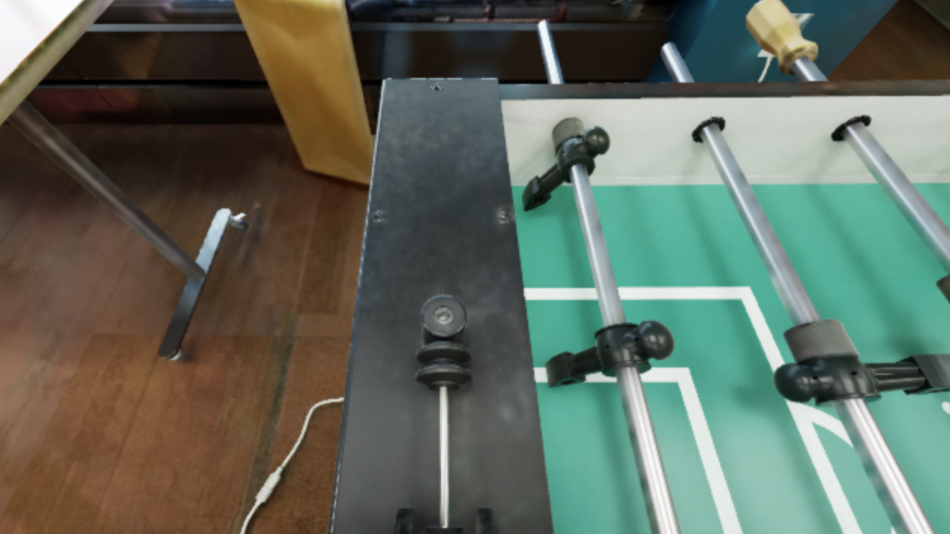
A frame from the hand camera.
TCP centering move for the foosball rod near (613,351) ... 0.122 m to the right, 0.066 m up
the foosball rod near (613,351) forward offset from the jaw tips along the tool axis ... 0.098 m
